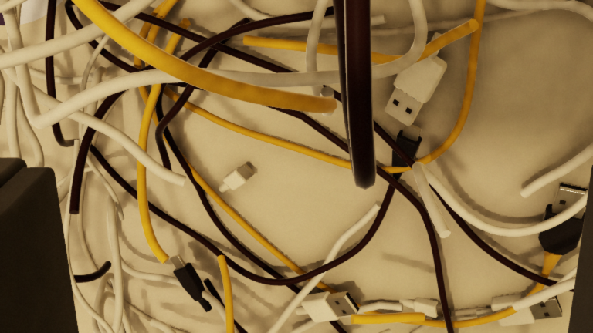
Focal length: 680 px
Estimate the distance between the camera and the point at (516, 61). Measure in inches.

roughly 10.1 inches

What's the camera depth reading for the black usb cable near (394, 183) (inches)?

roughly 11.7 inches

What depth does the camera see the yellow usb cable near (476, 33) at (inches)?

roughly 9.6 inches

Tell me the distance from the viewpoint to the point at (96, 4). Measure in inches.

roughly 5.4 inches

